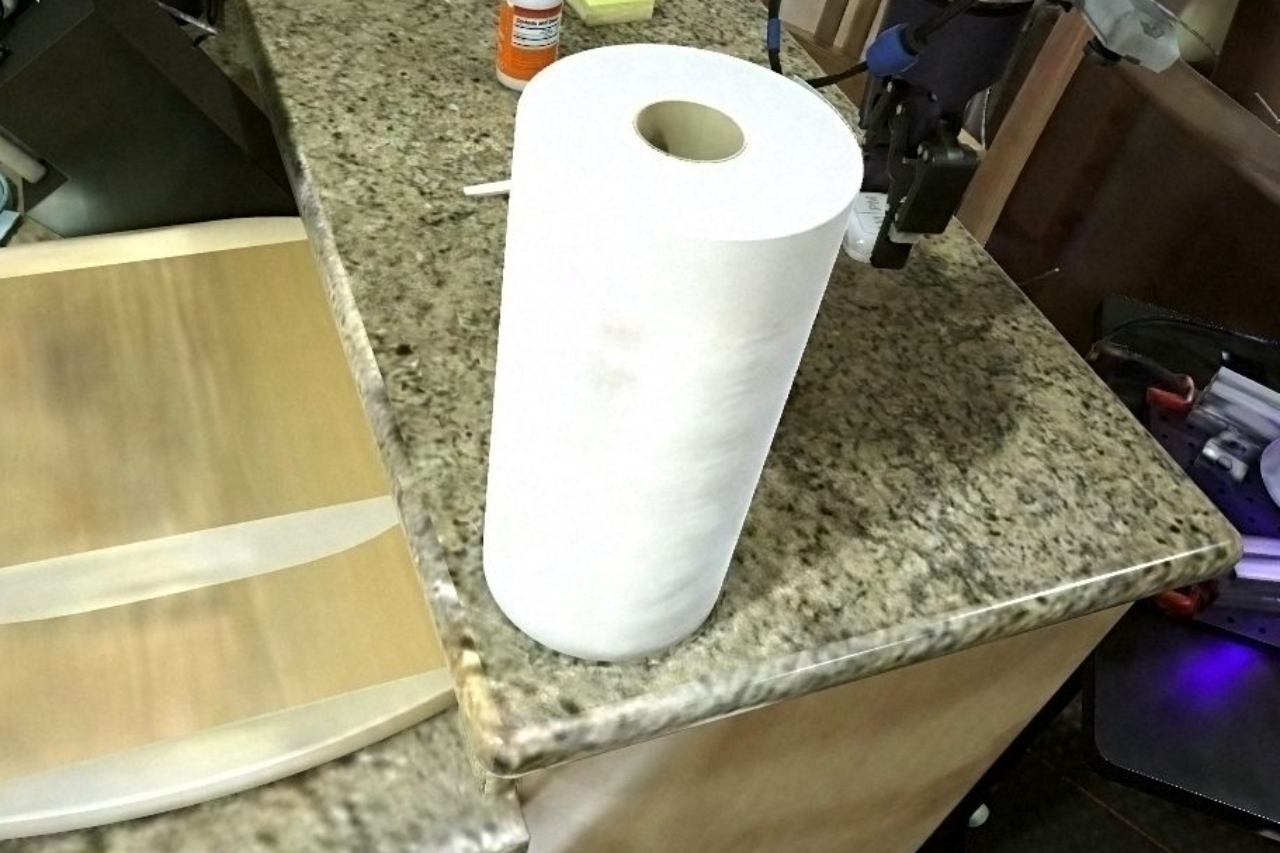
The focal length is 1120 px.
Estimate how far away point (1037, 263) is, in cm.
192.6
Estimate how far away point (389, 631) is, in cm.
69.3
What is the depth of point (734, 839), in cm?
87.6
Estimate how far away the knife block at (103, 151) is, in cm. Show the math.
Actual span ≈ 19.9 cm
Edge pixels: (33, 219), (205, 53)
Span in pixels = √((205 − 33)² + (219 − 53)²) = 239 px
Distance = focal length × actual span ÷ span in pixels = 1120 × 19.9 ÷ 239 = 93.3 cm
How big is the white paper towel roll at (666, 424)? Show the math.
Actual span ≈ 29.7 cm
Edge pixels: (647, 656), (697, 49)
Span in pixels = √((697 − 647)² + (656 − 49)²) = 609 px
